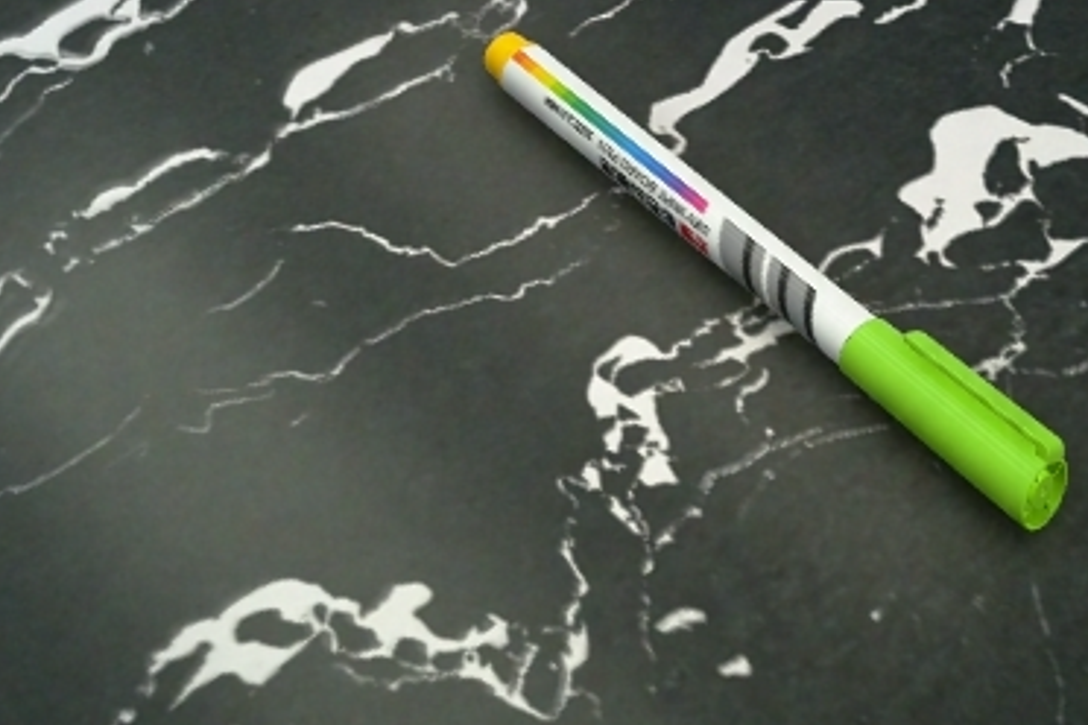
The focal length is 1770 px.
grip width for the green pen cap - 0.5 inches
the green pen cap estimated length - 1.7 inches
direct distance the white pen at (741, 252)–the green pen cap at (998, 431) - 2.2 inches
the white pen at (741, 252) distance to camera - 11.8 inches
